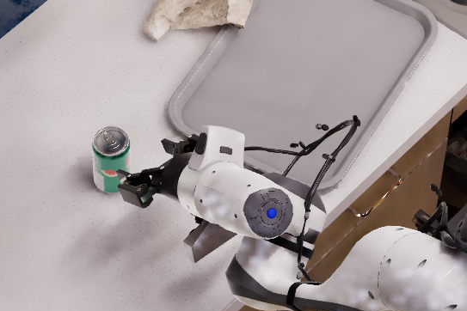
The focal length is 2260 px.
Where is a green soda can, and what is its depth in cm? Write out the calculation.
Position in the image: (113, 147)
Opposite edges: (93, 159), (130, 159)
Span in the image = 130 - 93 = 37 px
Actual span: about 5.7 cm
Depth = focal length * actual span / span in the image = 2260 * 5.7 / 37 = 348.2 cm
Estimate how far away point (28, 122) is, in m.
3.53
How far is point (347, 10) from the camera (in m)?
3.65
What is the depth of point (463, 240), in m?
2.84
